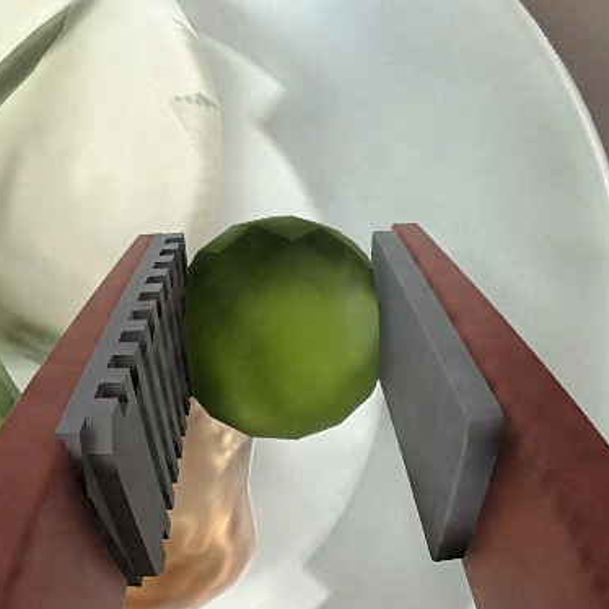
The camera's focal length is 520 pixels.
Q1. Need depth of the lime @ (267, 300) from the camera.
A: 35 millimeters B: 63 millimeters
A1. B: 63 millimeters

Q2. Need depth of the spot at (357, 240) from the camera.
A: 201 millimeters B: 40 millimeters C: 69 millimeters D: 118 millimeters
A2. D: 118 millimeters

Q3. Need depth of the spot at (245, 482) from the camera.
A: 205 millimeters B: 45 millimeters C: 96 millimeters D: 438 millimeters
A3. C: 96 millimeters

Q4. Need depth of the spot at (162, 189) from the camera.
A: 30 millimeters B: 92 millimeters C: 52 millimeters D: 161 millimeters
A4. B: 92 millimeters

Q5. Need depth of the spot at (271, 64) from the camera.
A: 81 millimeters B: 163 millimeters C: 115 millimeters D: 230 millimeters
A5. C: 115 millimeters

Q6. Need depth of the spot at (398, 604) from the camera.
A: 98 millimeters B: 46 millimeters C: 209 millimeters
A6. A: 98 millimeters

Q7. Let me check the distance from the lime @ (267, 300) to the spot at (162, 189).
A: 42 millimeters B: 23 millimeters
A7. A: 42 millimeters

